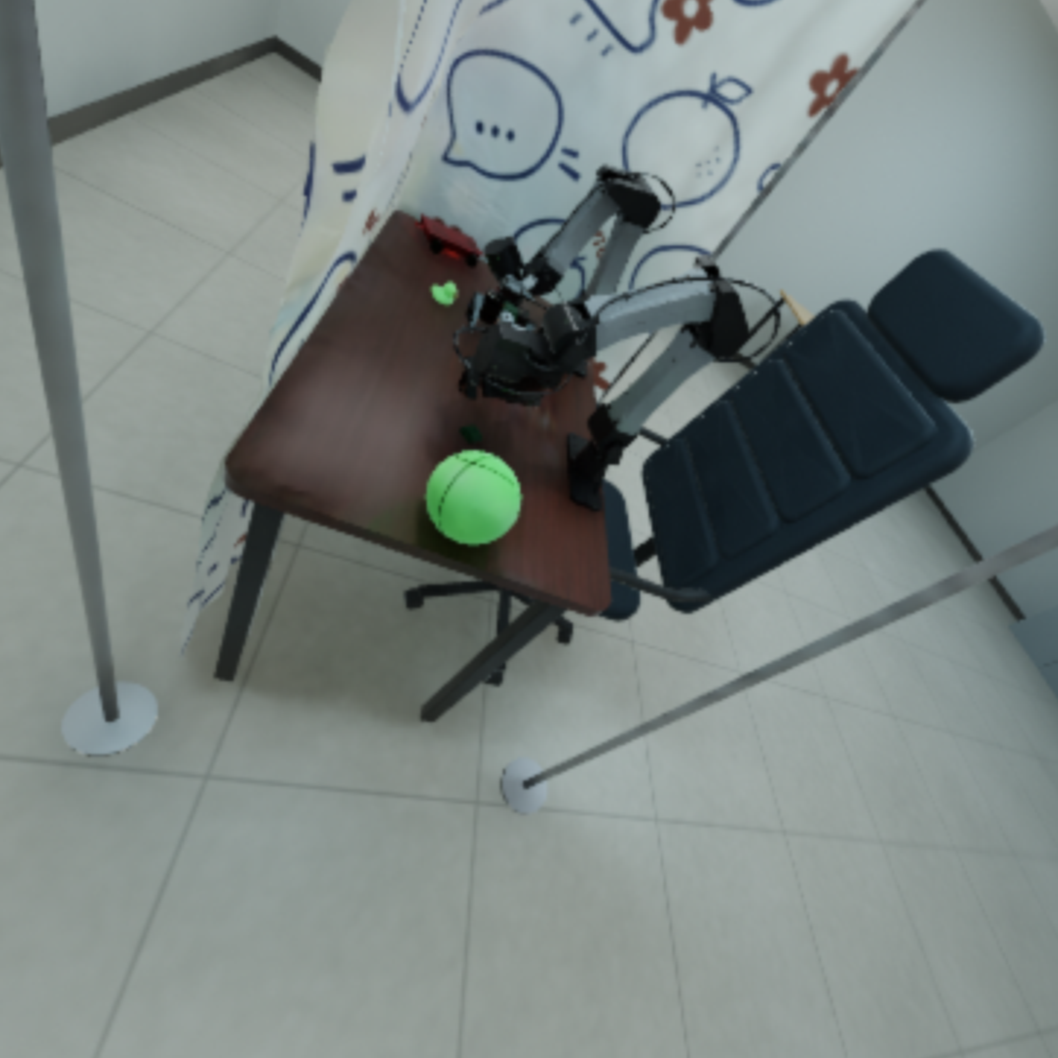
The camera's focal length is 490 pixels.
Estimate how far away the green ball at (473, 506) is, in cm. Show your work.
True span ≈ 12.8 cm
Edge pixels: (473, 450), (473, 543)
Span in pixels = 543 - 450 = 93 px
Depth = focal length * true span / span in pixels = 490 * 12.8 / 93 = 67.4 cm
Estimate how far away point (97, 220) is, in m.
1.660
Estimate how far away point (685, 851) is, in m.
1.509
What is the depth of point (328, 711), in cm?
119.8
